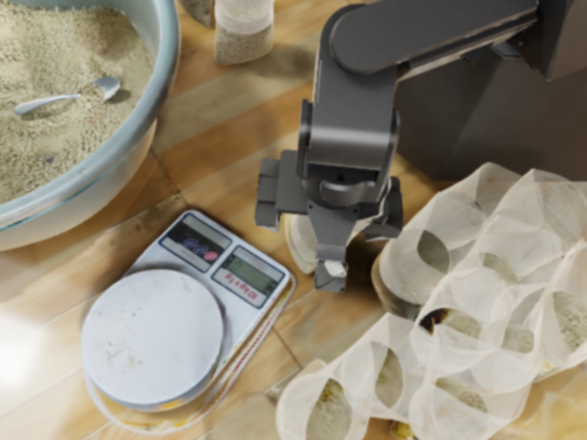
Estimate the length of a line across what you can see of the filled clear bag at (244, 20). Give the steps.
Physical span ≈ 7.2 cm
Edges: (216, 20), (273, 20)
Span in pixels = 273 - 216 = 57 px
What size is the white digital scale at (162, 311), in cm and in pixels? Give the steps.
Physical span ≈ 21.3 cm
Edges: (109, 398), (236, 235)
Span in pixels = √((236 - 109)² + (398 - 235)²) = 207 px
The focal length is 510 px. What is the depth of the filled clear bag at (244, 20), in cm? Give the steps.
Distance = focal length · physical span / span in pixels = 510 · 7.2 / 57 = 64.4 cm
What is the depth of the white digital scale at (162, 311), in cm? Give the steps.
Distance = focal length · physical span / span in pixels = 510 · 21.3 / 207 = 52.5 cm
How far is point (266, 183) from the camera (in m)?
0.486
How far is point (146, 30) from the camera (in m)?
0.597
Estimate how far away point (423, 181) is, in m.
0.683
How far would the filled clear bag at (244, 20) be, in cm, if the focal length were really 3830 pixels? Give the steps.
Distance = focal length · physical span / span in pixels = 3830 · 7.2 / 57 = 483.8 cm
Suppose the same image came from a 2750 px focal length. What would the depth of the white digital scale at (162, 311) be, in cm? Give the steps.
Distance = focal length · physical span / span in pixels = 2750 · 21.3 / 207 = 283.0 cm
